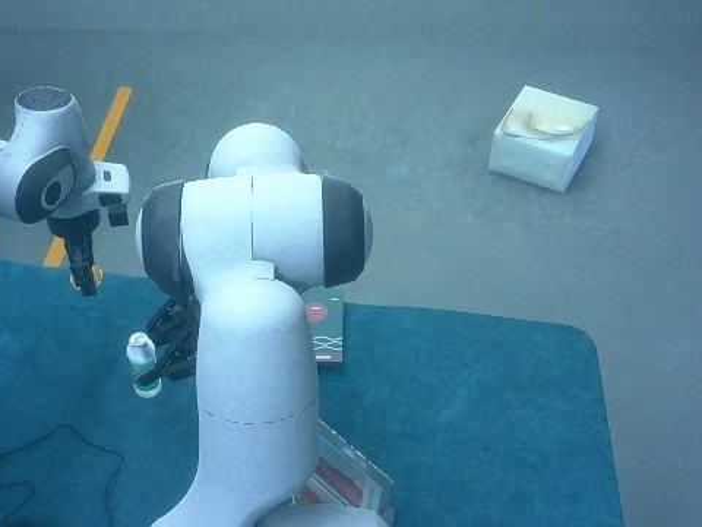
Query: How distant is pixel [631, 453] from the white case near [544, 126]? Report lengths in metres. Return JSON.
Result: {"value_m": 1.05}
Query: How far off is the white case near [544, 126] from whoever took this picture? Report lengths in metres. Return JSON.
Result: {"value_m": 3.03}
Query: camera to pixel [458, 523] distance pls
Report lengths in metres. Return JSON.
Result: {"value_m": 1.44}
